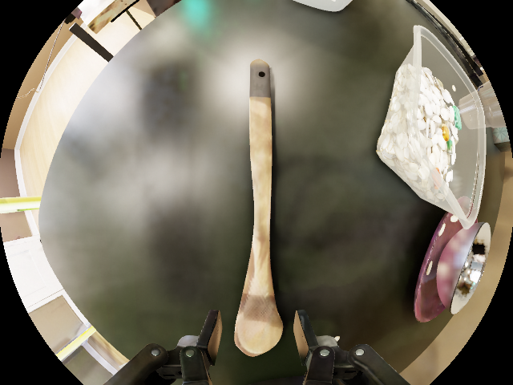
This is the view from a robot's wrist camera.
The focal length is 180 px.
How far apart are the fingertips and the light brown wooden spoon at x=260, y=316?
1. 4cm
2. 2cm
1. 4cm
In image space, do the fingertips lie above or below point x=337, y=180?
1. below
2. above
1. below
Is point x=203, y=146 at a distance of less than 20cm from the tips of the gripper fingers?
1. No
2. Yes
2. Yes
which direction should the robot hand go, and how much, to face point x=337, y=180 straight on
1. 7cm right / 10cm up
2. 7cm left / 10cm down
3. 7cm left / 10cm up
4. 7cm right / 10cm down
1. 7cm right / 10cm up
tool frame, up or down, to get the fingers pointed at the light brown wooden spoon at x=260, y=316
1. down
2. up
1. down
